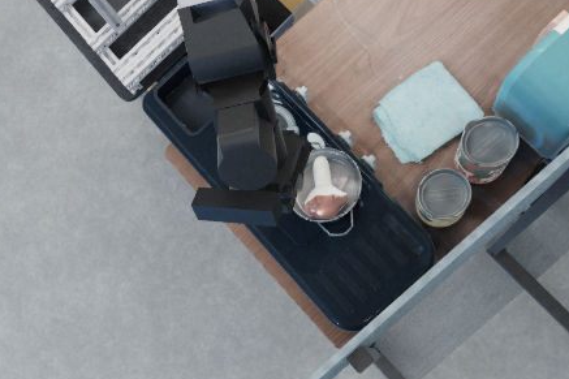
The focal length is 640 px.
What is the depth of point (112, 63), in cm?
104.0
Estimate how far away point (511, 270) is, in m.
1.473
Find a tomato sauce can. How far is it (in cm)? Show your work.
Position in the image: (478, 162)
Opposite edges: (460, 142), (512, 157)
Span in pixels = sqrt((512 - 460)^2 + (157 - 142)^2) = 54 px
True span: about 6.4 cm
Depth = focal length * true span / span in pixels = 640 * 6.4 / 54 = 75.9 cm
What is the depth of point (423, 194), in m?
0.832
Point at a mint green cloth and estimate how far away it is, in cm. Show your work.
Position in the image: (413, 119)
Opposite edges: (385, 141), (460, 86)
Span in pixels = sqrt((460 - 385)^2 + (141 - 86)^2) = 93 px
True span: about 12.3 cm
Depth = focal length * true span / span in pixels = 640 * 12.3 / 93 = 84.6 cm
